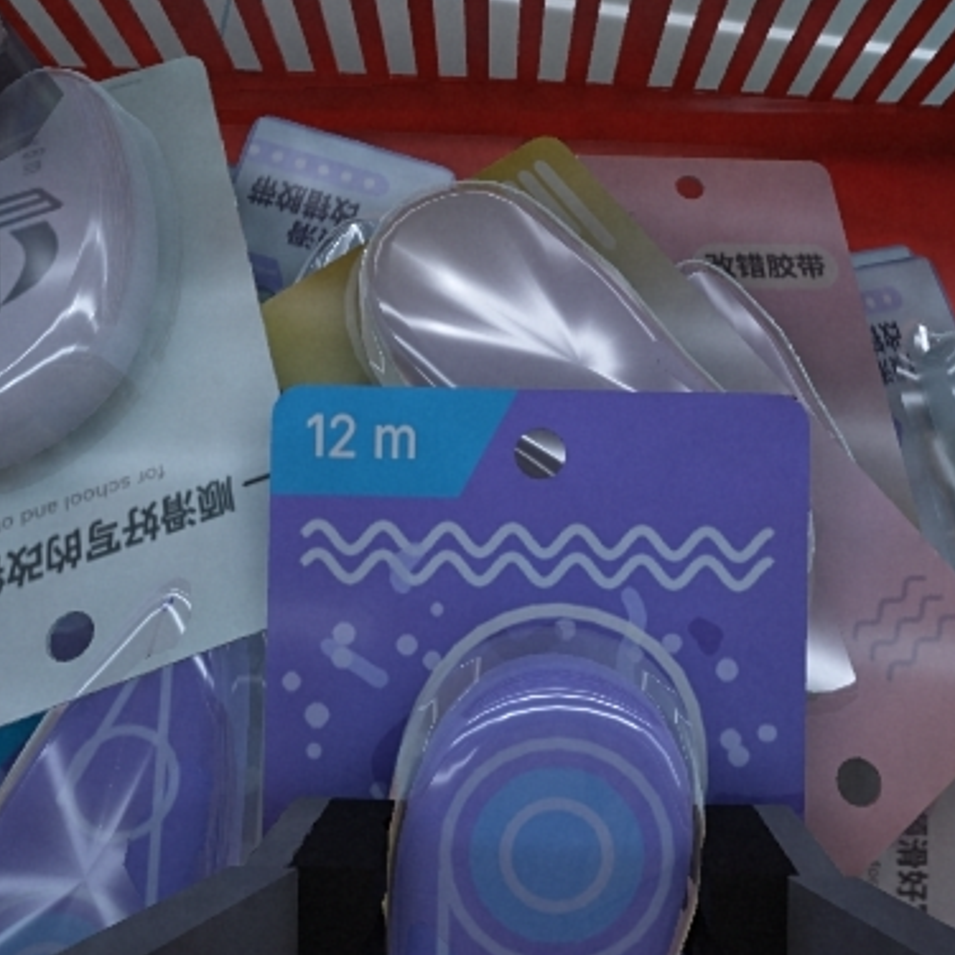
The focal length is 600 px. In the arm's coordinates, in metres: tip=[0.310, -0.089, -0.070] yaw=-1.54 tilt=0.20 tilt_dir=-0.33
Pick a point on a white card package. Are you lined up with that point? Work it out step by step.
White card package: pixel (128, 449)
Where the gripper would land: (531, 797)
Error right in the picture ~ -0.067 m
Error up in the picture ~ 0.057 m
Picture right, in the arm's axes = (cos(yaw), sin(yaw)) = (cos(-1.54), sin(-1.54)) = (0.031, -1.000)
Picture up, in the arm's axes = (-sin(yaw), cos(yaw)) = (1.000, 0.031)
Move = error right * picture right + error up * picture up = -0.067 * (0.031, -1.000) + 0.057 * (1.000, 0.031) = (0.055, 0.069) m
Target = tip + move = (0.310, -0.089) + (0.055, 0.069) = (0.365, -0.020) m
Distance to move = sqrt(0.055**2 + 0.069**2) = 0.088 m
Lined up (within 0.02 m)? 0.088 >= 0.02, so no
